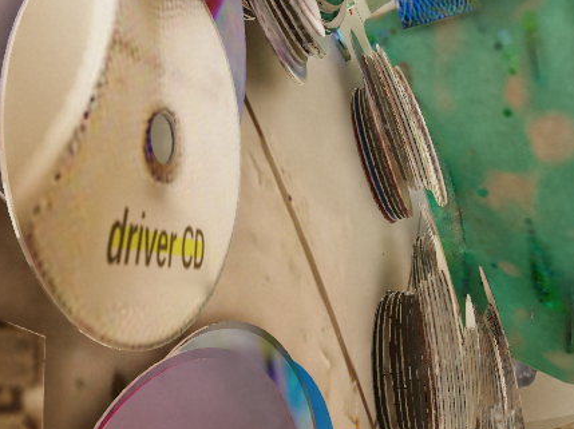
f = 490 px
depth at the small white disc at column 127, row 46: 7.7 centimeters.
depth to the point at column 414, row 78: 43.2 centimeters.
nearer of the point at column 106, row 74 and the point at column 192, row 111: The point at column 106, row 74.
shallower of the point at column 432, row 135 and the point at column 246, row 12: The point at column 246, row 12.
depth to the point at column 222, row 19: 13.4 centimeters.
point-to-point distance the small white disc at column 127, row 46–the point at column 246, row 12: 16.6 centimeters.
